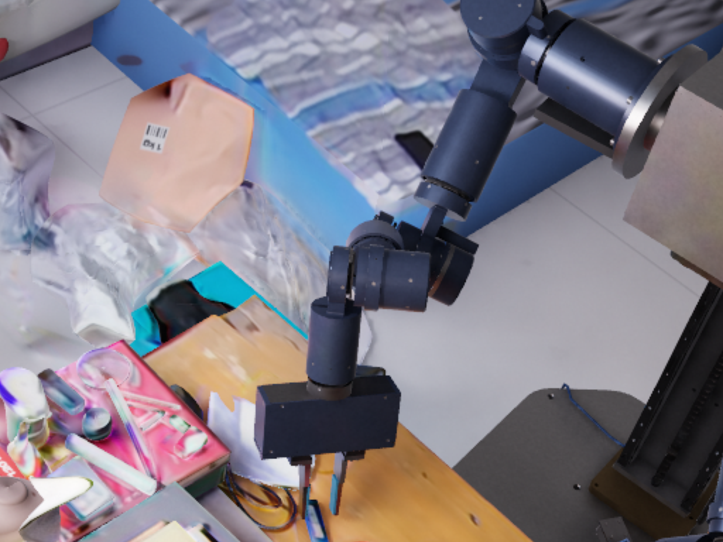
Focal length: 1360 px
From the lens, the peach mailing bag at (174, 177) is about 3.0 m away.
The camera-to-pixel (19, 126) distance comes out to 2.8 m.
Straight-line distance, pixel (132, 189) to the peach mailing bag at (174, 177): 0.1 m.
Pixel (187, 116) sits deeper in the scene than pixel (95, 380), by 1.4 m.
